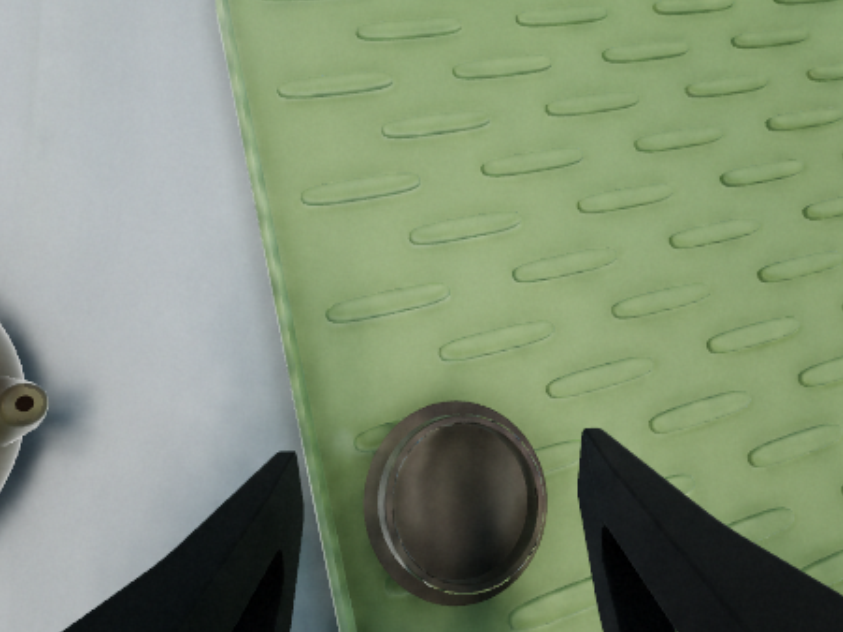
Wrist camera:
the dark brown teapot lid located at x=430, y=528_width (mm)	50
